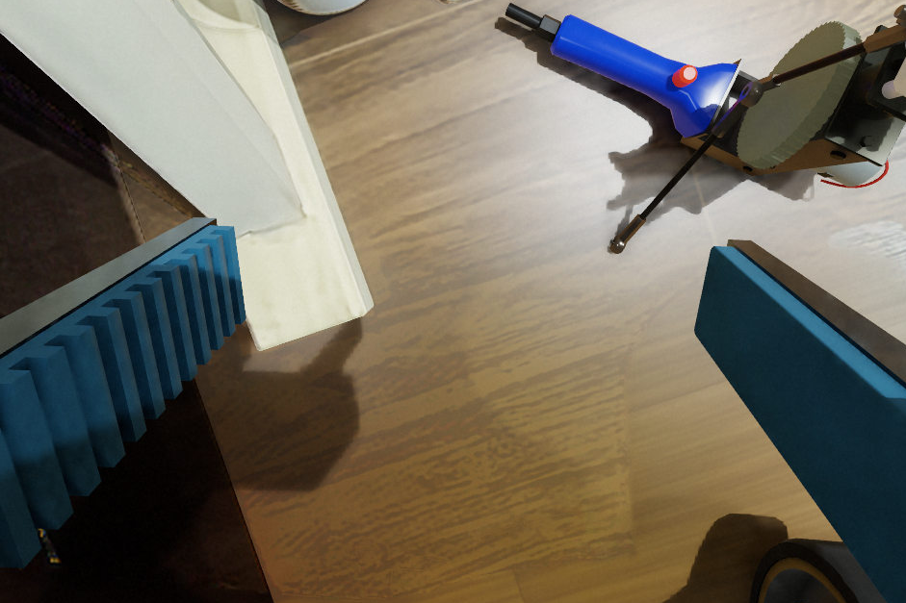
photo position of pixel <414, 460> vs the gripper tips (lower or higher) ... lower
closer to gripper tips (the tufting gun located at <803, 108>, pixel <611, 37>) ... the tufting gun
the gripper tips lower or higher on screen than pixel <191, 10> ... lower
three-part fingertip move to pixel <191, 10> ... 19.7cm to the left; 5.8cm up; 31.5cm forward
